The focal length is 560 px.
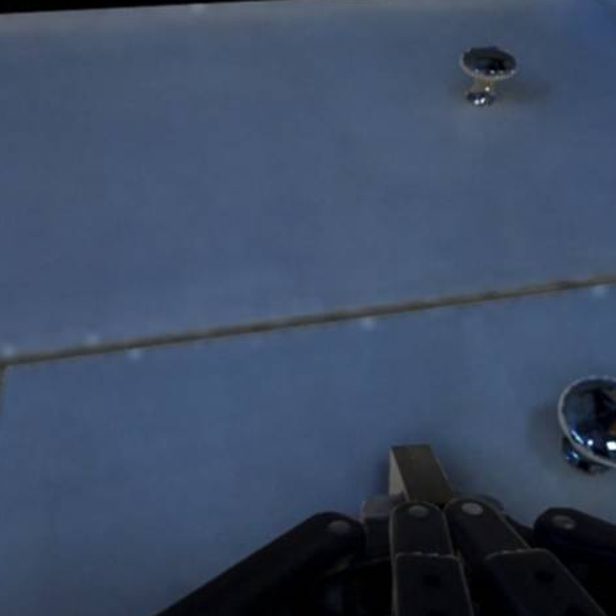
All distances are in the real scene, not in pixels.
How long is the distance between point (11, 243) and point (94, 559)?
0.151 metres

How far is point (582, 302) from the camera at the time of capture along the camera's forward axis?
0.731ft

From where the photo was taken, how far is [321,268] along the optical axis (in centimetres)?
23.8

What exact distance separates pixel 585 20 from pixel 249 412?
1.275ft

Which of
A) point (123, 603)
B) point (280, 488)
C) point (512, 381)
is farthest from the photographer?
point (512, 381)

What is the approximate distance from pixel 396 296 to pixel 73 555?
0.146 meters

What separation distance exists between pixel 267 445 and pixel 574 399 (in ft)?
0.319

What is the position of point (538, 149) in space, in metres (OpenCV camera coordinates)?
(0.121, -0.082, 0.299)

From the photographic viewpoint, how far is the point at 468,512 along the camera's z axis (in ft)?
0.383

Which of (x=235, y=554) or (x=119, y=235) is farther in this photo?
(x=119, y=235)

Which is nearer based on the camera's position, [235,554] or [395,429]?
[235,554]

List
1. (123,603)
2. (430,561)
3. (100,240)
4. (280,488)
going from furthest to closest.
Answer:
(100,240)
(280,488)
(123,603)
(430,561)

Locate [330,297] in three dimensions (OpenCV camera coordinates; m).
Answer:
(0.009, -0.004, 0.226)

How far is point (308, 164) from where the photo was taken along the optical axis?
0.290m

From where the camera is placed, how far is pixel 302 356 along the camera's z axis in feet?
0.673

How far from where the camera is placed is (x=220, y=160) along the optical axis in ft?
0.958

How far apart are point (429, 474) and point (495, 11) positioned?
0.390 meters

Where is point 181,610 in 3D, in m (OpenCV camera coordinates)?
(-0.021, 0.050, 0.088)

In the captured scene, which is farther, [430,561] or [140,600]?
[140,600]

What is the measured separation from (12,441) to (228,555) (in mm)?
83

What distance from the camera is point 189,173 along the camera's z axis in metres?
0.284

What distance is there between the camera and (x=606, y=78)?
1.156 ft

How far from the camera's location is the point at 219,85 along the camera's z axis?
344 millimetres
